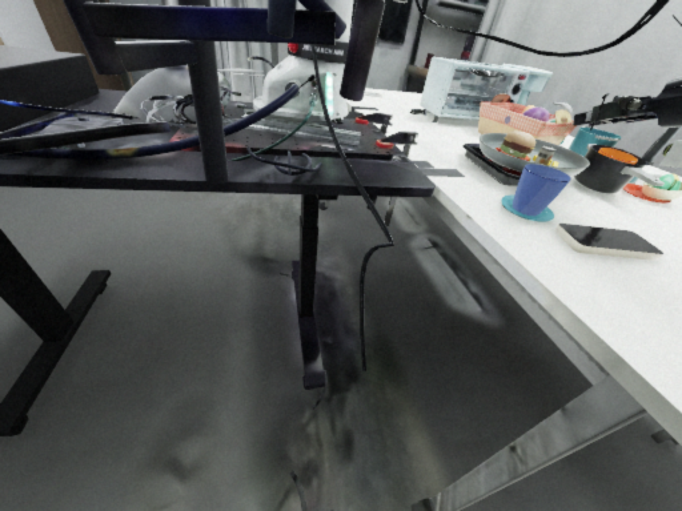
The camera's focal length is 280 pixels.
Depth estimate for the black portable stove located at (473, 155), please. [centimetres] In camera coordinates, the black portable stove located at (473, 155) has a depth of 76.0 cm.
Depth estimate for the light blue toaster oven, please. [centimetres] In camera coordinates, the light blue toaster oven has a depth of 103.1 cm.
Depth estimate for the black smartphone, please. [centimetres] In camera coordinates, the black smartphone has a depth of 46.3 cm.
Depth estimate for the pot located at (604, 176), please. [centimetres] In camera coordinates, the pot located at (604, 176) has a depth of 66.2 cm.
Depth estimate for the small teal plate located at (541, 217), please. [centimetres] In camera coordinates, the small teal plate located at (541, 217) has a depth of 54.1 cm.
